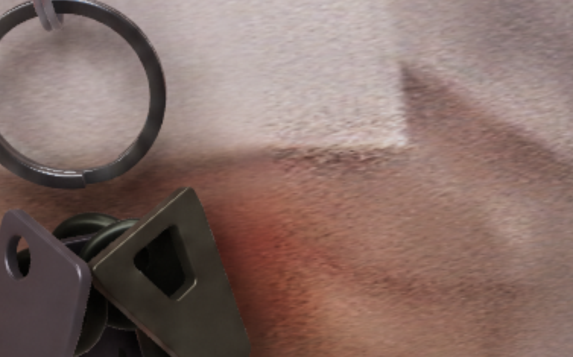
1. If I'm looking through this camera, how far away is the spot at pixel (392,87)? Reply in plain English.
Around 15 centimetres.
2. Which of the two, the spot at pixel (421,325) or the spot at pixel (190,8), is further from the camera? Reply in plain English.
The spot at pixel (421,325) is farther.
3. What depth does the camera see the spot at pixel (394,113) at? Reply in plain English.
Close to 15 centimetres.
4. Is the spot at pixel (512,328) set back farther from the camera than the spot at pixel (180,198)?
yes
5. Where along the depth axis is the spot at pixel (260,312), counting from the camera? Reply in plain English.
Close to 16 centimetres.
